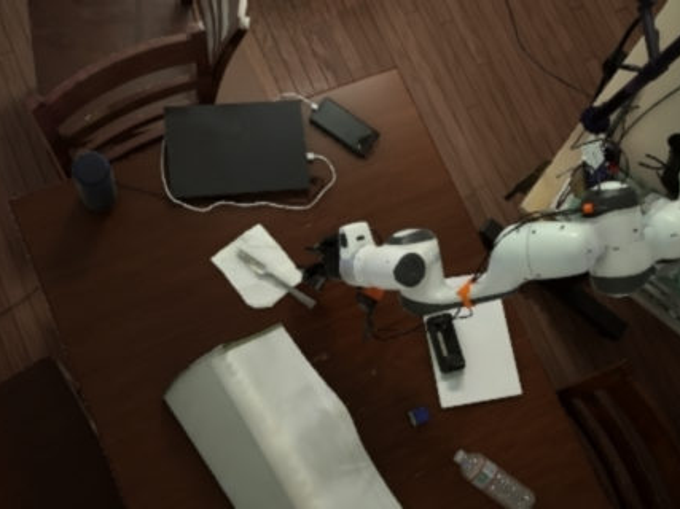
For the log: distance between the white napkin located at <255, 244> and the clear plastic bottle located at <480, 470> in m?
Answer:
0.72 meters.
What is the depth value of the chair located at <82, 96> in m?
Answer:
1.89 meters.
At what distance from the camera does the black laptop located at <207, 137> appear in m?
Answer:
2.03 meters.
Does the gap between the lens and the black phone located at <365, 137> exceed 1.4 meters? Write 1 for yes and 0 for no.
Answer:
1
Of the two, the clear plastic bottle located at <480, 470> and the spot at pixel <325, 24>, which one is farther back?
Answer:
The spot at pixel <325, 24>.
1 meter — is the white napkin located at <255, 244> closer than that to the camera? Write 1 for yes and 0 for no.
Answer:
0
If I'm looking through this camera, how far away is the spot at pixel <371, 86> in m?
Answer:
2.16 meters.
Tell me the distance from the camera to the spot at pixel <306, 174>. Measure in m.
Answer:
2.05 meters.
